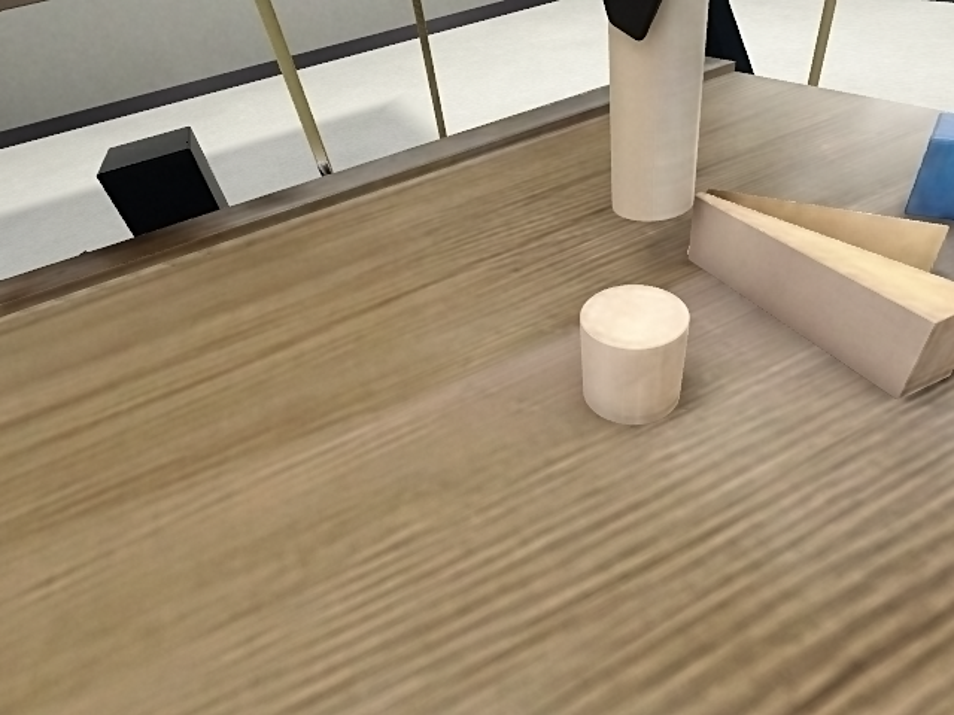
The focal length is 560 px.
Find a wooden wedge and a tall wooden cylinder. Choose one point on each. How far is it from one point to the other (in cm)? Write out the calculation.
Wooden wedge: pixel (753, 250), depth ~ 18.4 cm
Tall wooden cylinder: pixel (643, 94), depth ~ 17.3 cm
Gap in the image plane ~ 6.1 cm
Depth gap = 18.4 - 17.3 = 1.1 cm
Straight-line distance = sqrt(gap in the image plane**2 + depth gap**2) = sqrt(6.1**2 + 1.1**2) = 6.2 cm
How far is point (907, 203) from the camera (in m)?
0.22
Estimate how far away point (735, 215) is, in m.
0.19
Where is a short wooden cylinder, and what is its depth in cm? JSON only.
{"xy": [631, 349], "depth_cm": 14.3}
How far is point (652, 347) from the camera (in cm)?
14.2
